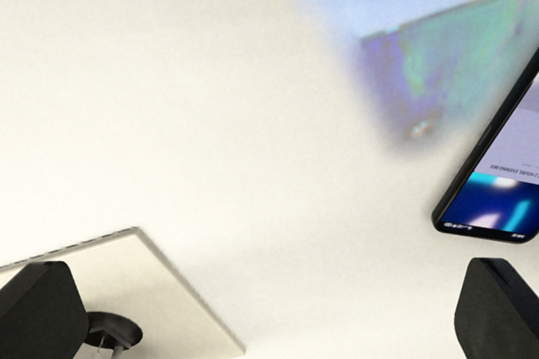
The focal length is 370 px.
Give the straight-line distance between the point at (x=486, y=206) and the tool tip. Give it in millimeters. 189 millimeters
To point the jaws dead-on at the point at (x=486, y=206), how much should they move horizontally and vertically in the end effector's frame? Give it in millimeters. right: 126 millimeters, down: 54 millimeters
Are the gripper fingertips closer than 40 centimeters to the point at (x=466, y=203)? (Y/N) Y
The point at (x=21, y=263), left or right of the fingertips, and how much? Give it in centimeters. left: 18.9 centimeters
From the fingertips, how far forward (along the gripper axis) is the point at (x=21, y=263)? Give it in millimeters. 134 millimeters
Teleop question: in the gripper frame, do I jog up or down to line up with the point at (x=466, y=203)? down
